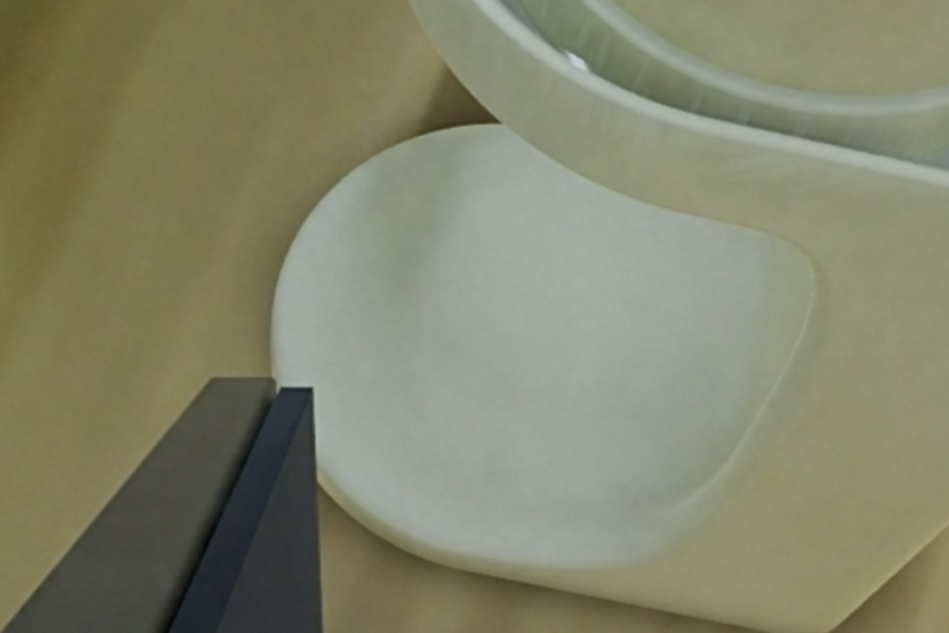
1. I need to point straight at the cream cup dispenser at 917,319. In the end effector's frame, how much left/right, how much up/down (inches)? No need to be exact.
2 inches right / 1 inch down.
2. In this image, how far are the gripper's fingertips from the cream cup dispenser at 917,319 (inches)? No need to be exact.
6 inches.
